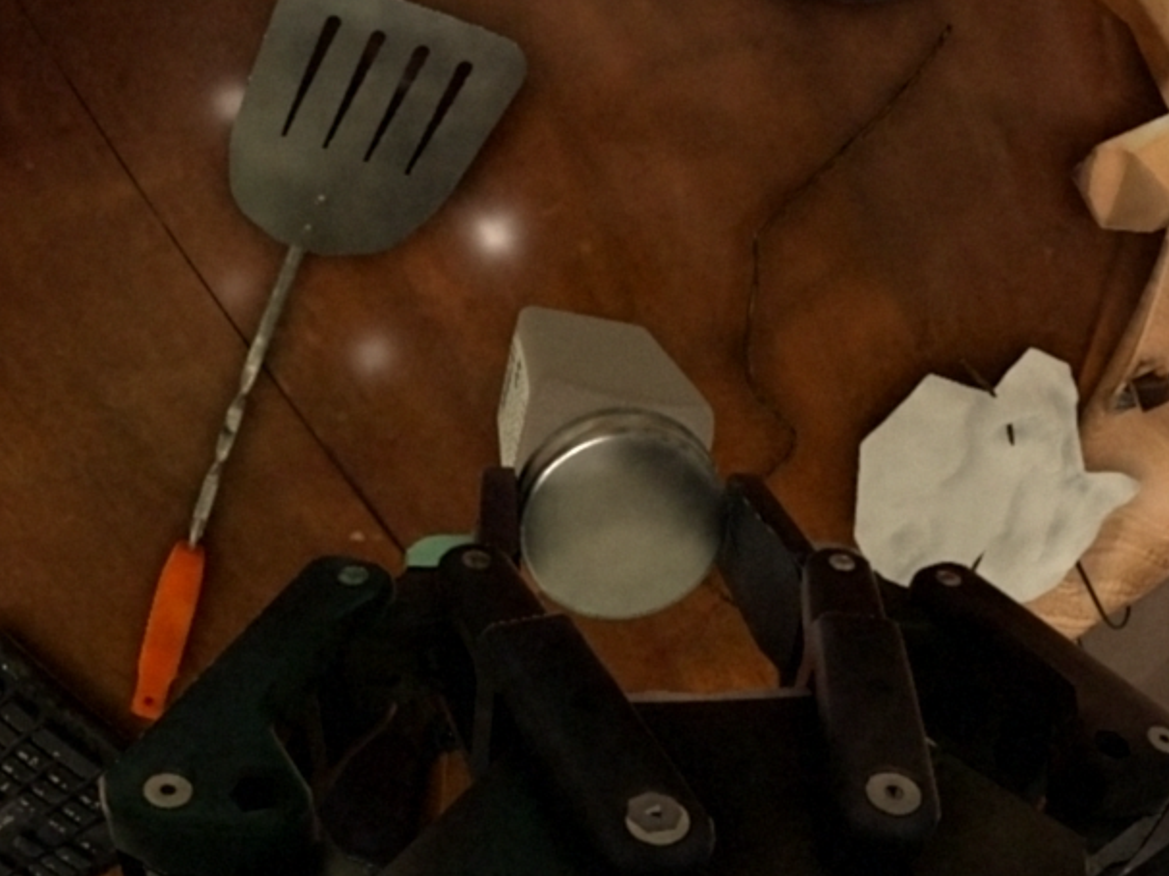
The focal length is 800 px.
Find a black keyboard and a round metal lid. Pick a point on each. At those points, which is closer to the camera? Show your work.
Black keyboard: pixel (10, 811), depth ≈ 33.8 cm
Round metal lid: pixel (616, 512), depth ≈ 15.3 cm
Compare the depths: 15.3 < 33.8
Closer to the camera: round metal lid
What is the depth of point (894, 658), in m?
0.089
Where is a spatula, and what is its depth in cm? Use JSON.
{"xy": [361, 217], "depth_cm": 23.9}
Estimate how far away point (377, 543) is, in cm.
29.0
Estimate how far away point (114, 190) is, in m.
0.243
